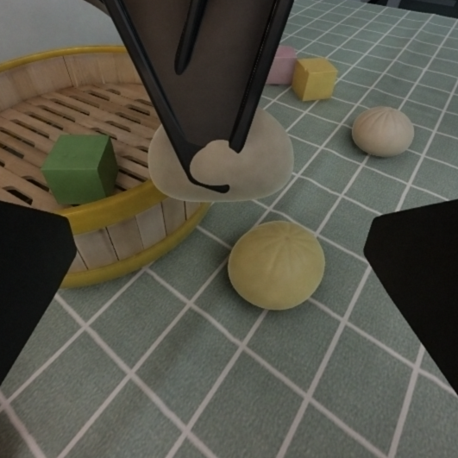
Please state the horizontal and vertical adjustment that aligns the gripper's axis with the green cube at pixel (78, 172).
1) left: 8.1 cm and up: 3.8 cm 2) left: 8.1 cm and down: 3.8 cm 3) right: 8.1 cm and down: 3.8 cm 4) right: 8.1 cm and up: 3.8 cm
2)
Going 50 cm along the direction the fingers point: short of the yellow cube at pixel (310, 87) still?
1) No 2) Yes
1)
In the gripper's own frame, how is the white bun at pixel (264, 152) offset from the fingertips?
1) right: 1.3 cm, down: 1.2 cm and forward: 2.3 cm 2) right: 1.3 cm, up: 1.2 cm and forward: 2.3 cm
2)
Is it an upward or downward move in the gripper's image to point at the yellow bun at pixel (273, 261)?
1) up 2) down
2)
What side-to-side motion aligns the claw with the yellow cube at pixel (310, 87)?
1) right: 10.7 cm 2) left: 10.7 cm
1)
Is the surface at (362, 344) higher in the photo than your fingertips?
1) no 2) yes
1)
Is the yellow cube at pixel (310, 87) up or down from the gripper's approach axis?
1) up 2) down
2)
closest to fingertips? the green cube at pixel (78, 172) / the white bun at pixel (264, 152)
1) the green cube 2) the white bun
2)
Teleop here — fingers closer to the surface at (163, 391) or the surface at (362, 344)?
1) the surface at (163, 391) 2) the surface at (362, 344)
1)
